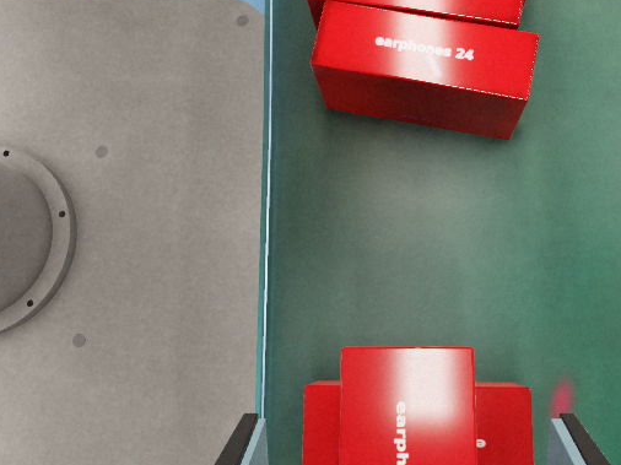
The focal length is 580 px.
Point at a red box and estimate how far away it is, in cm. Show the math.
Position in the image: (409, 77)
Endpoints: (312, 52), (530, 88)
Apparent size = √((530 - 312)² + (88 - 52)²) = 221 px
Actual size ≈ 12.1 cm
Distance = focal length × actual size / apparent size = 580 × 12.1 / 221 = 31.8 cm
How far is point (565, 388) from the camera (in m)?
0.35
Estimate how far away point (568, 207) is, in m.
0.37
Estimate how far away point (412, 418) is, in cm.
27.1
